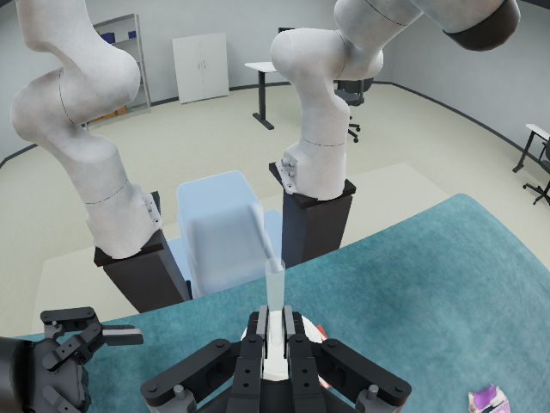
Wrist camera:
estimated 3D distance, the purple carton box at (473, 399) to the straw at (278, 281): 43.4 centimetres.
the straw at (278, 281) camera range: 13.3 centimetres.
depth to the spot at (291, 218): 70.5 centimetres.
farther object (the purple carton box at (473, 399) | the spot at (349, 377)): The purple carton box at (473, 399).
the spot at (115, 63) range from camera: 27.1 centimetres.
point-to-point distance the spot at (227, 348)–the spot at (70, 158): 39.4 centimetres.
direct distance the spot at (115, 63)–the spot at (349, 377): 44.4 centimetres.
viewer distance to the spot at (391, 400): 7.9 centimetres.
